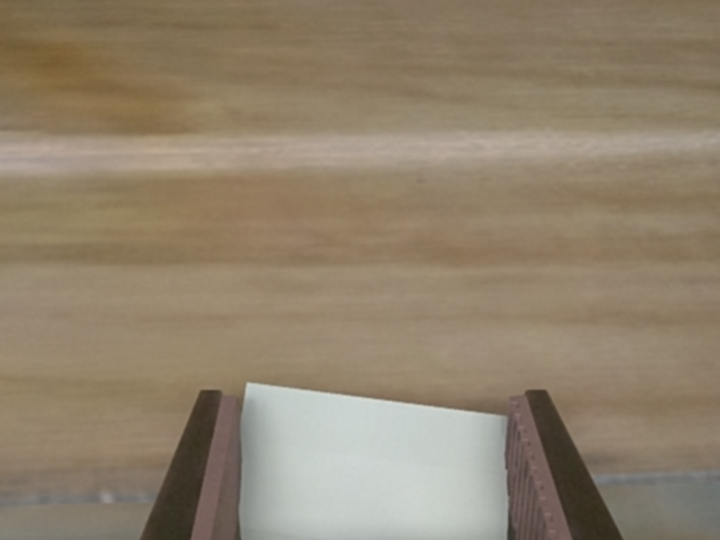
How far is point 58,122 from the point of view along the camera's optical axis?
255 mm

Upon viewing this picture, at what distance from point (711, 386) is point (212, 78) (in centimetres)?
14.7

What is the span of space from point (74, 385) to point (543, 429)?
0.359 feet

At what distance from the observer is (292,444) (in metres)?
0.187

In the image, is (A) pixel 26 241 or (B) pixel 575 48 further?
(B) pixel 575 48

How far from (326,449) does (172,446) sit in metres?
0.046

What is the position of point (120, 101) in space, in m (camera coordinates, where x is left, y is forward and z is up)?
(0.063, 0.259, 0.044)

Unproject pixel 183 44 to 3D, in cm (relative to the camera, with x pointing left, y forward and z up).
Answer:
(4.8, 26.8, 6.1)

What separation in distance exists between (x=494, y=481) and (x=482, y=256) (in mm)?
72

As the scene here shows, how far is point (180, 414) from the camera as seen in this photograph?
0.717 feet

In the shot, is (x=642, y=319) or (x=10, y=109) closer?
(x=642, y=319)

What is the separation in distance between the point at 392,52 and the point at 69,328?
4.46 inches

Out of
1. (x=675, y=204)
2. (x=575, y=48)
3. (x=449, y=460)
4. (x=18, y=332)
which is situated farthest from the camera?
(x=575, y=48)

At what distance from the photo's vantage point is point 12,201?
9.56 inches

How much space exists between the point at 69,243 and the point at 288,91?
7.0 cm

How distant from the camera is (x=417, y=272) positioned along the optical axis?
238 millimetres

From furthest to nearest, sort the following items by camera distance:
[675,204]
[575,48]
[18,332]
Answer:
[575,48], [675,204], [18,332]

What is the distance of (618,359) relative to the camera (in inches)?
9.02

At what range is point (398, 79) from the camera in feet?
0.871

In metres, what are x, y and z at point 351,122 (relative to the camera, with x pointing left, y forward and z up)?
(0.002, 0.258, 0.038)

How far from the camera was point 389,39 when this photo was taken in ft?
0.892

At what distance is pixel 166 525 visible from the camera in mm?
143

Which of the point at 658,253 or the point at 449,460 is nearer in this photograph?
the point at 449,460
